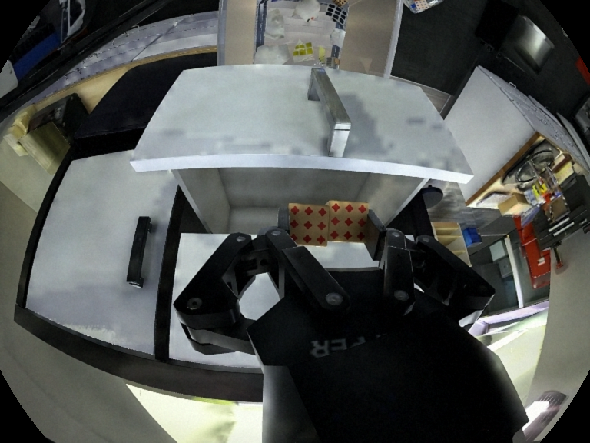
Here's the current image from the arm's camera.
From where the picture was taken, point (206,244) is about 0.276m away.
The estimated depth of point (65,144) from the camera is 0.492m.
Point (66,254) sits 0.239m from the camera.
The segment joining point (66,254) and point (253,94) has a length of 0.386m.
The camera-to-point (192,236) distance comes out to 0.279m.
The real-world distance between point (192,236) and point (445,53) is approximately 1.919m.
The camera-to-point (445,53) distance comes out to 1.071m.
